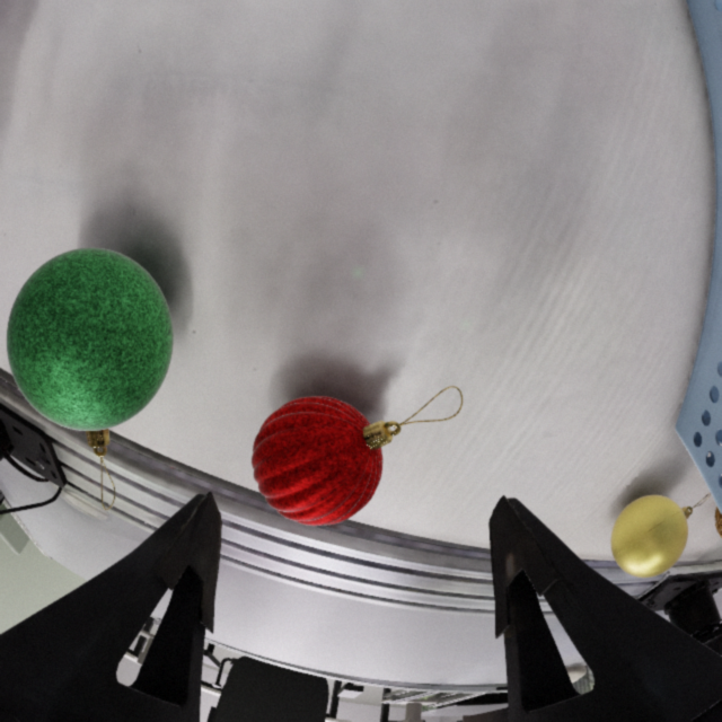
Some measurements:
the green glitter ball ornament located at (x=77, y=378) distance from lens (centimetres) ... 9.8
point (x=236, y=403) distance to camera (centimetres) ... 18.3
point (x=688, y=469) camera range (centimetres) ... 17.6
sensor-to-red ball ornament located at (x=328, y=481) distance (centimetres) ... 12.9
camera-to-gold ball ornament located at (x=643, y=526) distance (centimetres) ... 16.1
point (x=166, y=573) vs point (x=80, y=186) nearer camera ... point (x=166, y=573)
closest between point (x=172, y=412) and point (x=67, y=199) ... point (x=67, y=199)
